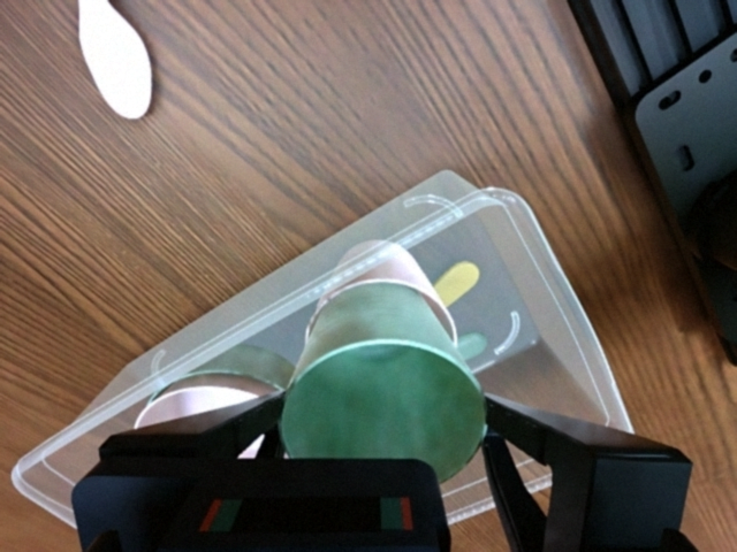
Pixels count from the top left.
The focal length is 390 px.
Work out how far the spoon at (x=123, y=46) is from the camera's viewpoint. 8.1 inches
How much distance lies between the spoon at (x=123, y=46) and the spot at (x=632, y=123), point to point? 10.8 inches
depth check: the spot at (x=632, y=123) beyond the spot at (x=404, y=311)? Yes
